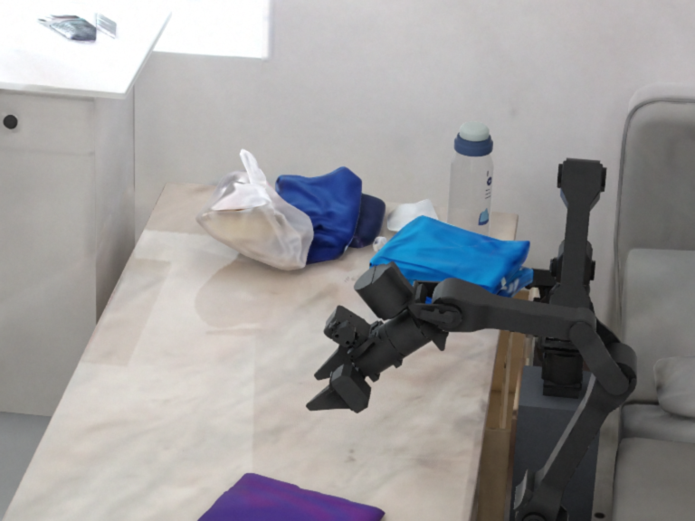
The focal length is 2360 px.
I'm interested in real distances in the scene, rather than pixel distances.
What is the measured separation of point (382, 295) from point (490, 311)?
153 mm

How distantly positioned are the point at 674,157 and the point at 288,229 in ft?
2.648

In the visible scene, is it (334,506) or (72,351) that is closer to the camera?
(334,506)

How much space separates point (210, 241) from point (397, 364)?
118.4 centimetres

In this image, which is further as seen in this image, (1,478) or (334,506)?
(1,478)

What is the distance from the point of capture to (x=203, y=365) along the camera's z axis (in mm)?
4049

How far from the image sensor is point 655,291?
4526 millimetres

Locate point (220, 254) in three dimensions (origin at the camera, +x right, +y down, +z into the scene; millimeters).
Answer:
(-238, -11, 4431)

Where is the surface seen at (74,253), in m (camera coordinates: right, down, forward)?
(-0.526, -0.013, 4.562)

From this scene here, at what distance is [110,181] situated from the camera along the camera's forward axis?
4636 millimetres

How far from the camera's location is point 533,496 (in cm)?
341.5

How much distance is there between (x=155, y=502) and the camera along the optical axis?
3.659 metres

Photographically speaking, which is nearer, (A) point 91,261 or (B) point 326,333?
(B) point 326,333

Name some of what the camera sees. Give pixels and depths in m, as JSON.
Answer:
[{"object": "white plastic bag", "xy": [241, 210], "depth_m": 4.337}]

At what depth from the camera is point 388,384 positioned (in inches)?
158.06

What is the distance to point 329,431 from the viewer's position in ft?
12.692

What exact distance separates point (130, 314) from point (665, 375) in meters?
0.951

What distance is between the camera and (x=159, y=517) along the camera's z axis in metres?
3.621
